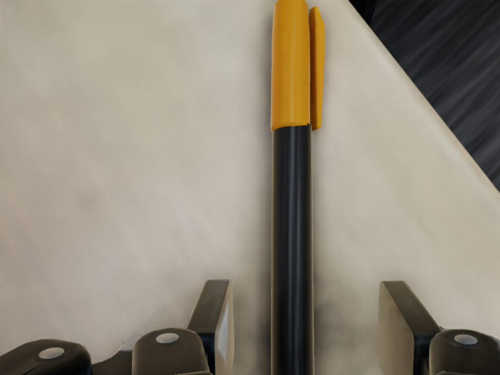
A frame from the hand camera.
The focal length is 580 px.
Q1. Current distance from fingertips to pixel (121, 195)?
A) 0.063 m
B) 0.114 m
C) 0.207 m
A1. A

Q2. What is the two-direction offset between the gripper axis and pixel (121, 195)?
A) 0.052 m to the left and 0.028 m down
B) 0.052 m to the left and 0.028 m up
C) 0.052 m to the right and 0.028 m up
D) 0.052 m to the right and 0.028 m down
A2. B

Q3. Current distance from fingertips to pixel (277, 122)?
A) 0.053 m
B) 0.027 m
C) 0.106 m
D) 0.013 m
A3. A

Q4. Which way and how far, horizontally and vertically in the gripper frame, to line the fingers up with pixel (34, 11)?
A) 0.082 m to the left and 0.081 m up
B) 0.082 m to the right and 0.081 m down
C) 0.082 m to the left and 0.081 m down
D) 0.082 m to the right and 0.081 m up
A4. A

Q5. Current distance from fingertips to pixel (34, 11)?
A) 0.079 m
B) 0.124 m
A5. B

